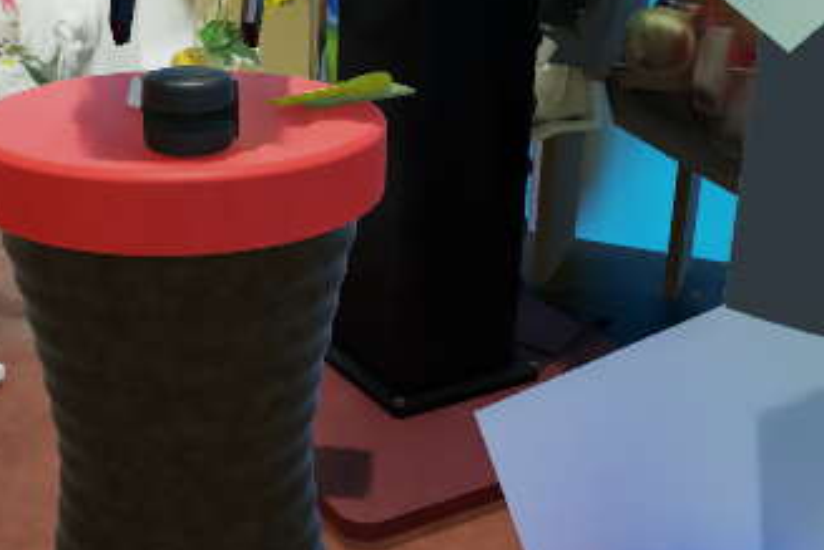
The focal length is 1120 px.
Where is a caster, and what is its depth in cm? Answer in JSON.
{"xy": [172, 121], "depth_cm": 60.9}
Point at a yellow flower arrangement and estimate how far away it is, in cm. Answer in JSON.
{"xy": [222, 36], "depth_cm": 171.3}
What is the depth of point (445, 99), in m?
1.093
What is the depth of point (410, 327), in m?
1.158
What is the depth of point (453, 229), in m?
1.144
